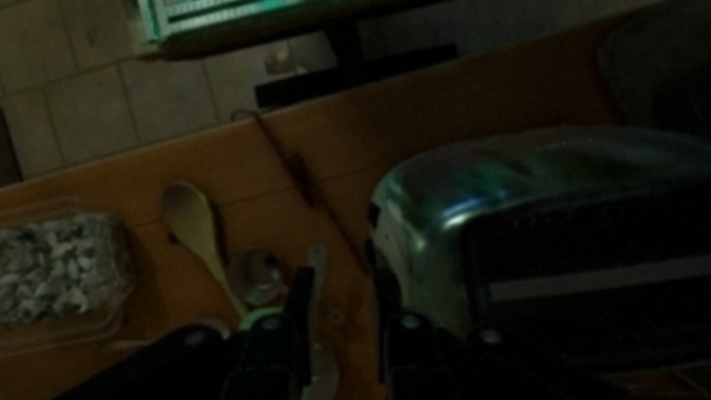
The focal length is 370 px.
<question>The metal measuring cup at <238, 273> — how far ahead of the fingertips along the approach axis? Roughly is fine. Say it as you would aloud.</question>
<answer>Twenty-five centimetres</answer>
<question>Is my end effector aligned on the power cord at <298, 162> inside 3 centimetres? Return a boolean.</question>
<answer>False</answer>
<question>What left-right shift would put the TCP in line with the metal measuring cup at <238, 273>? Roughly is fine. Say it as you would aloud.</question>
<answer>Left by eleven centimetres</answer>
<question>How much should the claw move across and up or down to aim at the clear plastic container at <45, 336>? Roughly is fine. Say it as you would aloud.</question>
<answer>Left by thirty centimetres / down by sixteen centimetres</answer>
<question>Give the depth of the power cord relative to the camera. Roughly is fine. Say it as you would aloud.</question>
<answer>Thirty-nine centimetres</answer>
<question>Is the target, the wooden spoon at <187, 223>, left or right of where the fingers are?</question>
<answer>Left</answer>
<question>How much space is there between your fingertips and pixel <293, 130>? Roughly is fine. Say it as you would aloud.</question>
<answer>Twenty-eight centimetres</answer>
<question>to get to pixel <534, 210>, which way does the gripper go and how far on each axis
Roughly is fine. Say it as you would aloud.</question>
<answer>Right by eleven centimetres / up by one centimetre / forward by seven centimetres</answer>
